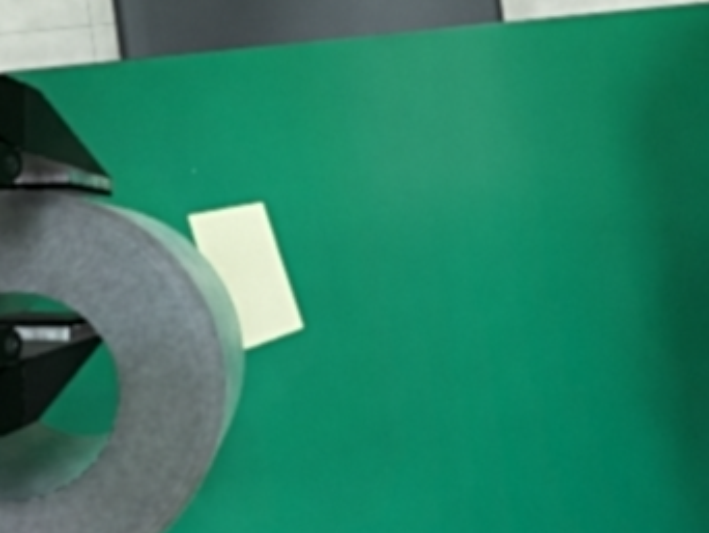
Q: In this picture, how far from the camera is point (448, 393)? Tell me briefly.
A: Looks like 262 millimeters.
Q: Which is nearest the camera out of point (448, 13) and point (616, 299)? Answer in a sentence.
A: Point (616, 299) is nearer the lens.
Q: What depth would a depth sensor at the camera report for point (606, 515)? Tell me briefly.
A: Somewhere near 271 millimeters.
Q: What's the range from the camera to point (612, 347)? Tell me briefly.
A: Looks like 269 millimeters.
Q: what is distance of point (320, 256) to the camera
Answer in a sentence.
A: It's 255 millimeters away.
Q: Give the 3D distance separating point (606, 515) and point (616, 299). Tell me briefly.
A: Best guess: 100 millimeters.
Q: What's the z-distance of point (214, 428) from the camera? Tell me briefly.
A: 146 millimeters or so.
